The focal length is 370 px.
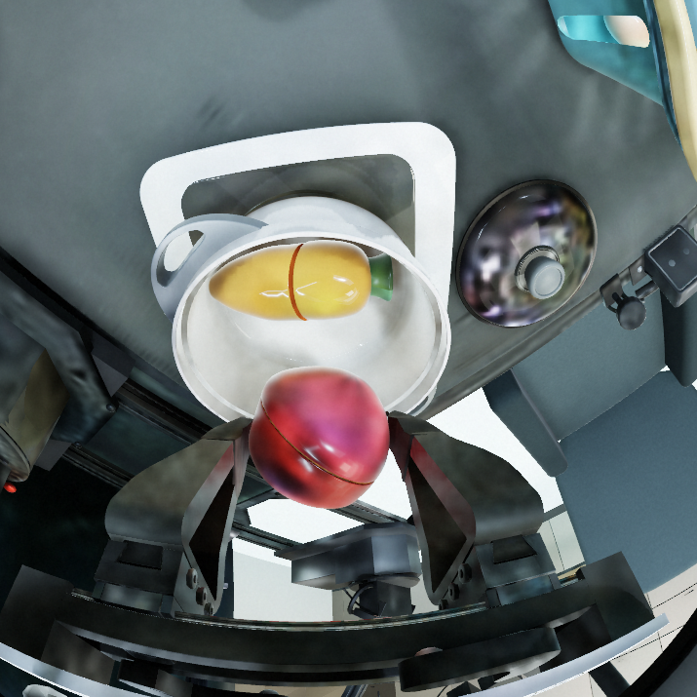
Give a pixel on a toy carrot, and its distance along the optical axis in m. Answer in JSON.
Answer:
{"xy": [348, 269], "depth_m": 0.152}

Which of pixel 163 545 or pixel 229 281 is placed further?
pixel 229 281

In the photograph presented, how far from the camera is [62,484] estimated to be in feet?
1.105

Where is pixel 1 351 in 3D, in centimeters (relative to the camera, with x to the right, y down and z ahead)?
(-23.2, 0.7, 17.3)

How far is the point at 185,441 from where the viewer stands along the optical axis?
31.0 cm

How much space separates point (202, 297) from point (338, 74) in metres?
0.133

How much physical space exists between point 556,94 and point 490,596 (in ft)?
0.782

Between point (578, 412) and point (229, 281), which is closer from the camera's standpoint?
point (229, 281)

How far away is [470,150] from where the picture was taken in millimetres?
184

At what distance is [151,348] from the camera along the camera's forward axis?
0.848ft

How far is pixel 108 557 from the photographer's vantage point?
0.209ft

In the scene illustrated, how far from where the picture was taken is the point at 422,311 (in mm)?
176

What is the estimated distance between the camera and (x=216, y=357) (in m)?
0.181

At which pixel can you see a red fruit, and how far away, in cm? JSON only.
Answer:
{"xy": [294, 400], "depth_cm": 12.1}

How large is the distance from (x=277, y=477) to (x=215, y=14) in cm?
21.0

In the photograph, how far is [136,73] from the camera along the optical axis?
134 millimetres

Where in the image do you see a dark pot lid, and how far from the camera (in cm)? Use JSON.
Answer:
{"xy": [525, 249], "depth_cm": 21.4}

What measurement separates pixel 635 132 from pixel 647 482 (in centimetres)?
85.8

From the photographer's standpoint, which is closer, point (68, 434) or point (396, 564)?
point (68, 434)

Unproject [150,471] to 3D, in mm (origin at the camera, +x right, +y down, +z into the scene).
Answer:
(-54, 35, 90)
